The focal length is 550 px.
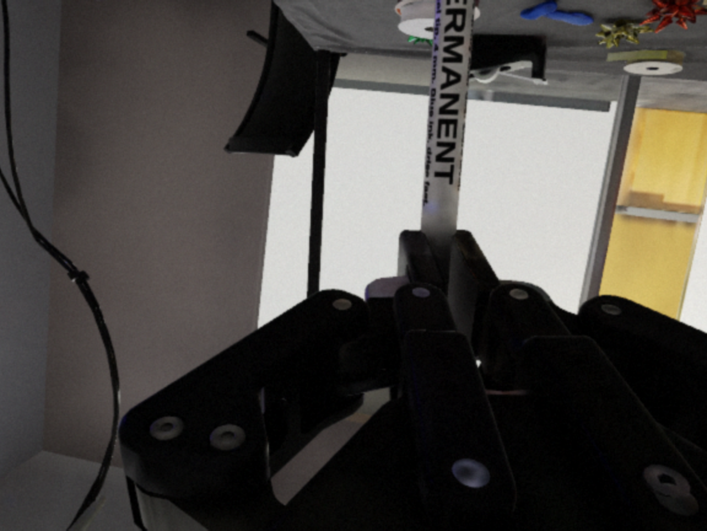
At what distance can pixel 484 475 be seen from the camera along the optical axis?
7.2cm

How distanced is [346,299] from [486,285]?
0.036m

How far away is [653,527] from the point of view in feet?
0.225

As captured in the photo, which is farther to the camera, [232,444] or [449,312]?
[449,312]

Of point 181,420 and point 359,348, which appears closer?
point 181,420

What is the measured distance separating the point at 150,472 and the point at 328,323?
45 millimetres

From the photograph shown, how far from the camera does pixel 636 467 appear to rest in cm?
7.6

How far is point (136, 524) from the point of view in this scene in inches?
3.53

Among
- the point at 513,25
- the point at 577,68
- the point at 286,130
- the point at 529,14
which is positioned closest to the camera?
the point at 529,14

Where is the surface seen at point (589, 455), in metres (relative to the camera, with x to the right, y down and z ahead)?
(0.034, 0.027, 0.081)

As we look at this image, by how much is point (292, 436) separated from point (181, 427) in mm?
32

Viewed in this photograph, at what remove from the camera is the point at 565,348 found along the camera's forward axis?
3.91 inches

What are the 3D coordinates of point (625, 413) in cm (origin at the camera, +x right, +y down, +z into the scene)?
(4.1, 2.2, 8.5)

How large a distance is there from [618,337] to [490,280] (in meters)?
0.031

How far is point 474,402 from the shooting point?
0.279ft

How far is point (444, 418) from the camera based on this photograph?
0.082 m

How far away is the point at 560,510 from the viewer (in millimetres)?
76
